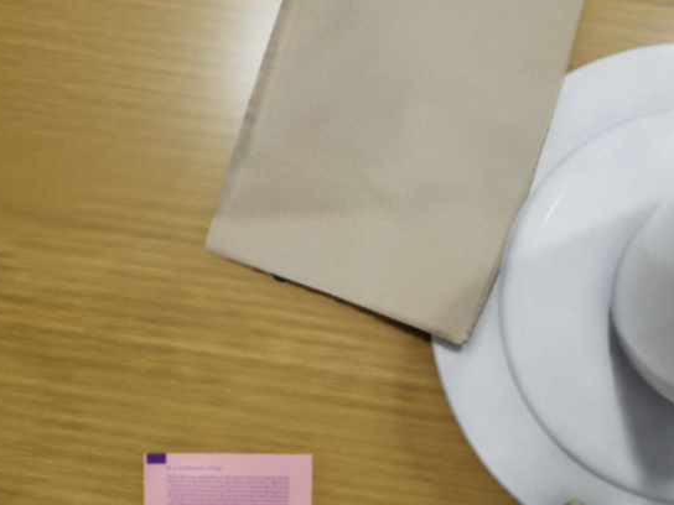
depth of the pink packet at (176, 495)
I need it in millimetres.
274 mm.
What's the camera depth reading for the brown napkin at (476, 29)? I need it in millimetres.
283 mm.
How far does the camera sit from point (6, 261)? I need it in millimetres.
284 mm.
What distance is point (156, 354) from the camera at? I need it in millimetres.
280 mm.
Length of the straight line joining the brown napkin at (476, 29) and the pink packet at (176, 495)? I need it in millimetres.
201 mm.
If I drew a straight line from point (156, 354) to point (625, 206), how long would it be? I need it in millimetres.
175 mm.
Tell me how far it is between point (659, 175) and point (296, 364). I need it in millimetres.
144 mm.
